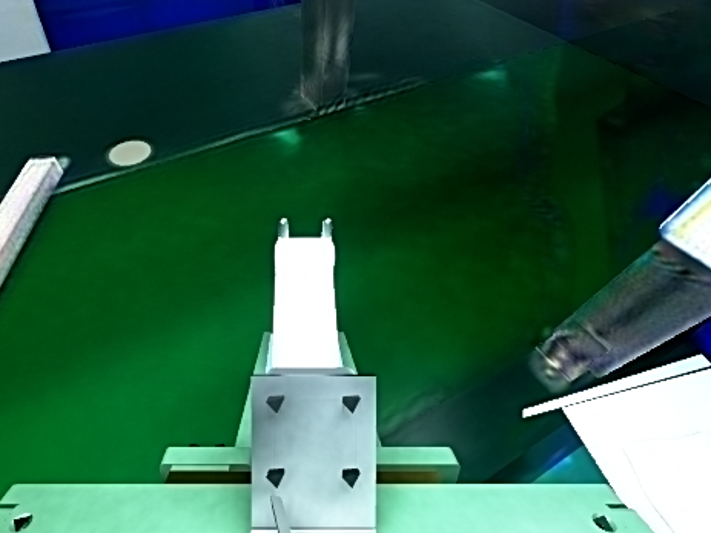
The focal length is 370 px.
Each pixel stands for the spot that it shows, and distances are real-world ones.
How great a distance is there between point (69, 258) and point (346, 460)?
1.134 ft

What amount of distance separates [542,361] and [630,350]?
0.168 feet

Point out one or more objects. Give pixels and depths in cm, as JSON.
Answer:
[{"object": "white strip", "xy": [668, 370], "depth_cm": 30.7}]

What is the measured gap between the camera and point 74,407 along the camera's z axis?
21.8cm

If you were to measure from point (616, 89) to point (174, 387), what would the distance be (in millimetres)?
677

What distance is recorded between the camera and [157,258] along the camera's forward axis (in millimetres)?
311

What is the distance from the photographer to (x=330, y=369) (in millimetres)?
91

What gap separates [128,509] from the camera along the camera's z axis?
72 millimetres

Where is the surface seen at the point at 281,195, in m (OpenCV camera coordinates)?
(-0.082, -0.071, 0.385)

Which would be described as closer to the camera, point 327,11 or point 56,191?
point 56,191

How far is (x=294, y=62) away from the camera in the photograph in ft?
1.887

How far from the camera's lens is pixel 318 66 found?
0.452 metres

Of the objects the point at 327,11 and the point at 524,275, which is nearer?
the point at 524,275

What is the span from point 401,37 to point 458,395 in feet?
1.969

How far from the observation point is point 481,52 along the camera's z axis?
64.3 centimetres

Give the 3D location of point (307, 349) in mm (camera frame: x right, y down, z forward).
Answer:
(-20, 34, 141)

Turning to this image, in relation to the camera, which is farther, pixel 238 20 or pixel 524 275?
pixel 238 20

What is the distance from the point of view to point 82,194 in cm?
35.1
